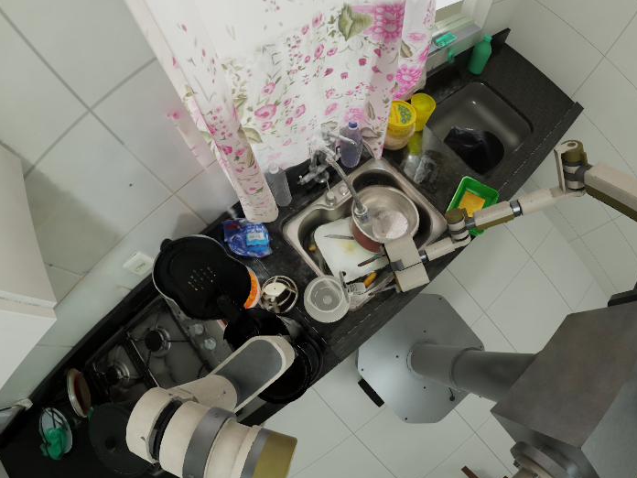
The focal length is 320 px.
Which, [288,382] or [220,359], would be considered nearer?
[220,359]

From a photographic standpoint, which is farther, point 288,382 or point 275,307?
point 275,307

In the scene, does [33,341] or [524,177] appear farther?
[524,177]

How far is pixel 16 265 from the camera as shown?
0.25 m

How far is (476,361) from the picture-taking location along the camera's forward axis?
30.80 inches

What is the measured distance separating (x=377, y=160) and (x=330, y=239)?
360 millimetres

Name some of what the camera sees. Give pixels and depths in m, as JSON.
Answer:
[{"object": "coffee carafe", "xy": [325, 307], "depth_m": 1.038}, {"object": "blue plastic package", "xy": [253, 238], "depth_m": 1.096}, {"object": "clear water bottle", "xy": [279, 191], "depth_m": 1.032}]

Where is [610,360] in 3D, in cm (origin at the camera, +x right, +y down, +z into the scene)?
(41.9, 17.0, 30.3)

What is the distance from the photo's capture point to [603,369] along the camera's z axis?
0.998 ft

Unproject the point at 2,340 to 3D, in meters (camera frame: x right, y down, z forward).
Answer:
(-0.355, 0.110, 0.224)

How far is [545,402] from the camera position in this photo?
367 mm

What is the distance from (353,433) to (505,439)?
1.04 m

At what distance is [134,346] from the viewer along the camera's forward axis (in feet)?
3.25

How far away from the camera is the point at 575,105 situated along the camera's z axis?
1.23m

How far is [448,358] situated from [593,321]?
61.0cm

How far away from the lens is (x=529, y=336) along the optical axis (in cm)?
177.8

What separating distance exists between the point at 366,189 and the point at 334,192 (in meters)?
0.13

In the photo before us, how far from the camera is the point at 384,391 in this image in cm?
143.2
